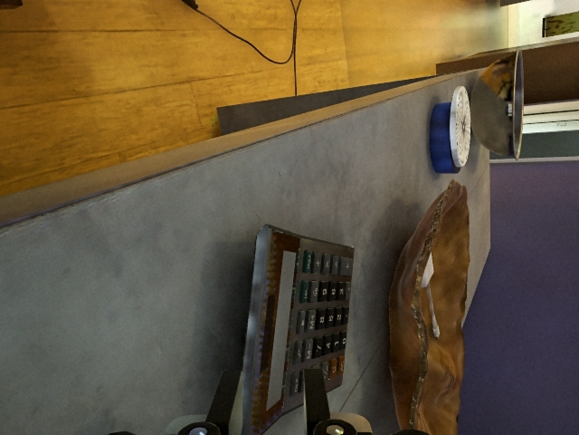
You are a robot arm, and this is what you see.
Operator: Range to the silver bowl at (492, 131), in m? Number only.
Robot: 0.718
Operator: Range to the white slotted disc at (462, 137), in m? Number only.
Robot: 0.542
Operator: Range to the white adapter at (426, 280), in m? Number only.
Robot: 0.453
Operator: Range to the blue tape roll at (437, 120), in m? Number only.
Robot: 0.522
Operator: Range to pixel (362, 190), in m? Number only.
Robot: 0.351
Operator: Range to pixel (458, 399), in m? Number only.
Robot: 0.512
